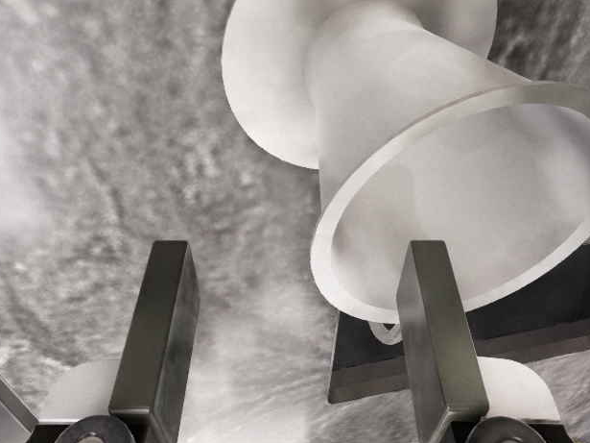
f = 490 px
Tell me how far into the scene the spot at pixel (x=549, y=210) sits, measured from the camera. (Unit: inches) 5 inches
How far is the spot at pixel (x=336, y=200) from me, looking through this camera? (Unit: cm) 9 centimetres
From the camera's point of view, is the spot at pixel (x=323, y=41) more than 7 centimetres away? yes
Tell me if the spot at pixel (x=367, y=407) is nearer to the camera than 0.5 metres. yes
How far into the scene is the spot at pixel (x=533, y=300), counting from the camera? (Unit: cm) 47 centimetres
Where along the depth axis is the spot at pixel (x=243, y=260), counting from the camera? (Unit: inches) 9 inches
